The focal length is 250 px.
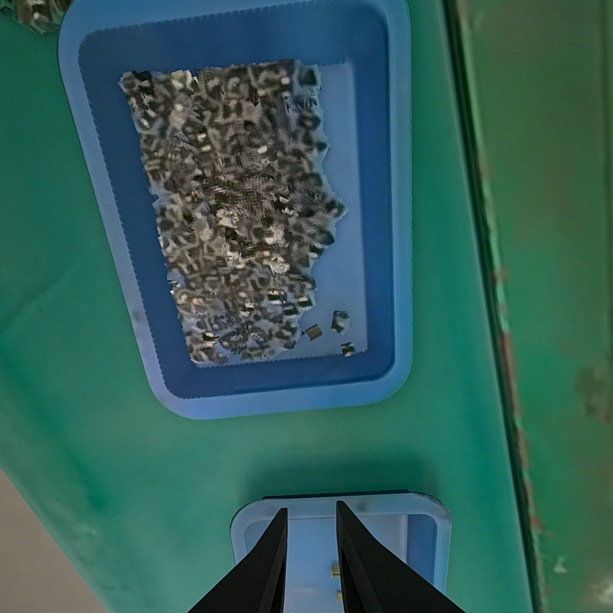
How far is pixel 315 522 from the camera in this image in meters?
0.154

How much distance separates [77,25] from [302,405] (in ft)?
0.518

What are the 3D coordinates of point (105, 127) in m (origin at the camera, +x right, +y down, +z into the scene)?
(-0.073, -0.065, 0.091)

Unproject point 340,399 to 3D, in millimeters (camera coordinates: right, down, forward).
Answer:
(16, 42, 114)

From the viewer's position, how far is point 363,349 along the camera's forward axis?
12.7 centimetres

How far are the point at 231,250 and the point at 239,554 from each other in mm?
162

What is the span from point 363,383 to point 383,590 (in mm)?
65

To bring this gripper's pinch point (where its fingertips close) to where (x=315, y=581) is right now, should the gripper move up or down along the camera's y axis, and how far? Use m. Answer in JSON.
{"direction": "down", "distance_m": 0.093}

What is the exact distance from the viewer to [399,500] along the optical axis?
12.8 centimetres

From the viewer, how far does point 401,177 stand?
0.302 feet

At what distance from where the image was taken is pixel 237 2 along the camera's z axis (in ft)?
0.262

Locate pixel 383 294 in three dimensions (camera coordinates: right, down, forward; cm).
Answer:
(3.3, -0.5, 10.8)

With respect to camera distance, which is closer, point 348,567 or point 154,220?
point 348,567

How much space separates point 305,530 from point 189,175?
0.671ft

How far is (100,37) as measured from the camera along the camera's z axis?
0.084m

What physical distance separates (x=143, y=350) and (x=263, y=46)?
126 millimetres

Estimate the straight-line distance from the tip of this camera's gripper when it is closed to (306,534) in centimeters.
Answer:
7.4

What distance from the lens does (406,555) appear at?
0.526 feet

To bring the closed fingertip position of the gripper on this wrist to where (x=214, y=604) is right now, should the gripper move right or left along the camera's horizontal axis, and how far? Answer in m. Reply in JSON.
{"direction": "left", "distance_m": 0.022}

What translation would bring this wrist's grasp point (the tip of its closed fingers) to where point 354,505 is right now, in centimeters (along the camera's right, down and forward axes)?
(2.2, 1.3, 2.4)

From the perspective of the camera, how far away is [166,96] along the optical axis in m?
0.097

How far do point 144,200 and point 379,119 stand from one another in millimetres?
98

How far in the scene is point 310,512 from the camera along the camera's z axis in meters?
0.130
